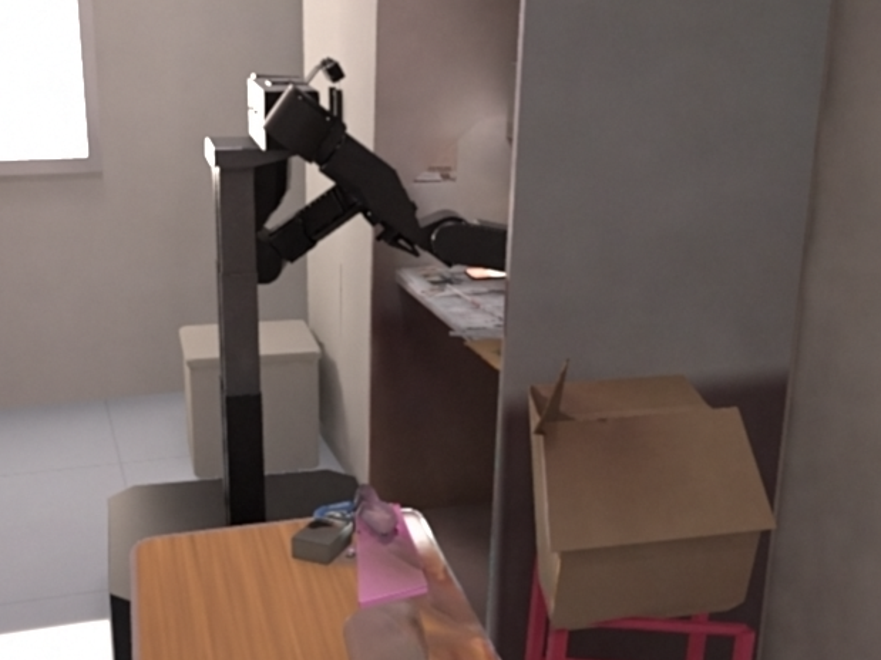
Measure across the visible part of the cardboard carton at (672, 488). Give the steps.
Real size ~ 36.7 cm
Edges: (535, 496), (762, 483)
Apparent size = sqrt((762 - 535)**2 + (496 - 483)**2) = 227 px
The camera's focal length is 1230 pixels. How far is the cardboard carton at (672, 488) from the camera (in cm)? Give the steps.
Distance = focal length * real size / apparent size = 1230 * 36.7 / 227 = 198.9 cm
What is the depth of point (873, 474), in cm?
224.0
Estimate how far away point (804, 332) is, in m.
2.401
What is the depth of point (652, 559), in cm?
196.0
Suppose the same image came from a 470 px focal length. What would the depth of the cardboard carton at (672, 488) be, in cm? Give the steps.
Distance = focal length * real size / apparent size = 470 * 36.7 / 227 = 76.0 cm
